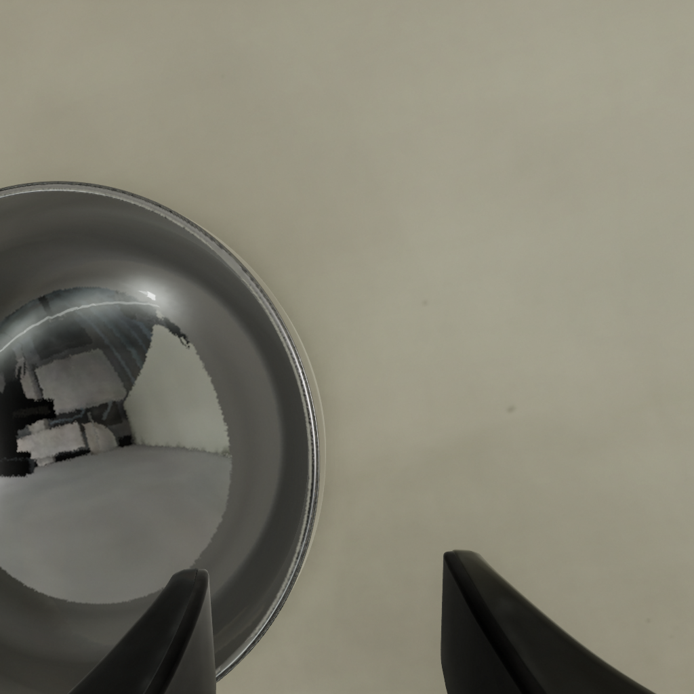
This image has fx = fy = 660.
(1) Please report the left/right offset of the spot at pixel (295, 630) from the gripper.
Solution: left 0.8 centimetres
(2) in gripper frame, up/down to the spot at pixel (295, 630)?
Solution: down 7.7 centimetres
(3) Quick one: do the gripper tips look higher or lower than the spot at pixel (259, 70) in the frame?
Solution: lower
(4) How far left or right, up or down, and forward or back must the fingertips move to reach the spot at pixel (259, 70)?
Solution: left 1.6 centimetres, up 10.7 centimetres, forward 13.9 centimetres
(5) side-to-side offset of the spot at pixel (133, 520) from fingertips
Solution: left 6.0 centimetres
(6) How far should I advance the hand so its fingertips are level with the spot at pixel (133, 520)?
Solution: approximately 9.7 centimetres
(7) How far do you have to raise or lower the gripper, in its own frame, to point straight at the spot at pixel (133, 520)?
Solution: down 3.8 centimetres
